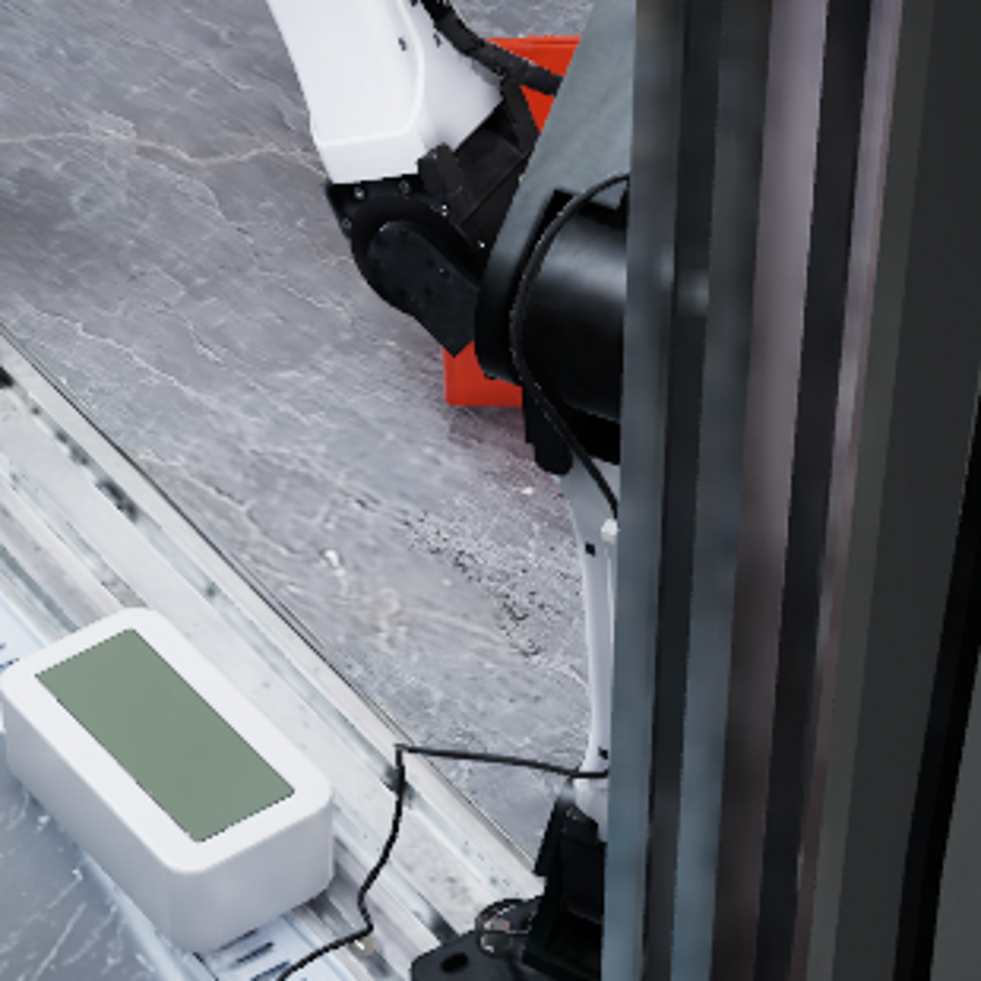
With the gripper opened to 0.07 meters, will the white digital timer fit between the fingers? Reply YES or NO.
NO
